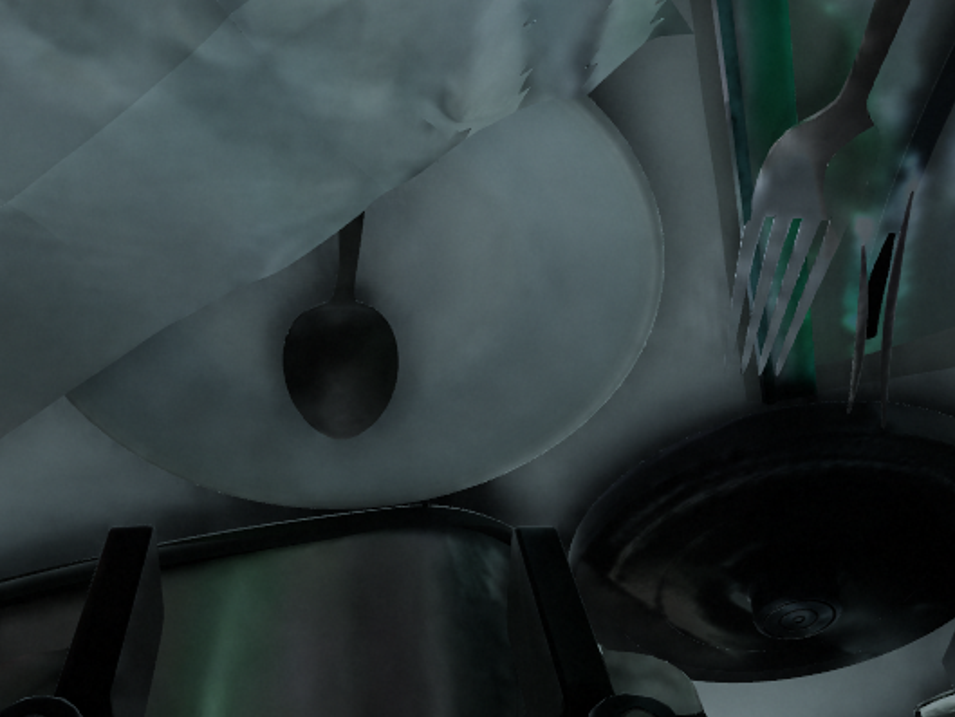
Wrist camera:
claw alignment to the silver fork at 807,156 (m; positive means right and down): (0.120, -0.035)
point 448,667 lateral displacement from the gripper axis (m; positive means right): 0.033
camera depth of the silver fork at 807,156 (m): 0.259
side shift to align with point 616,535 (m; count right as positive): 0.095
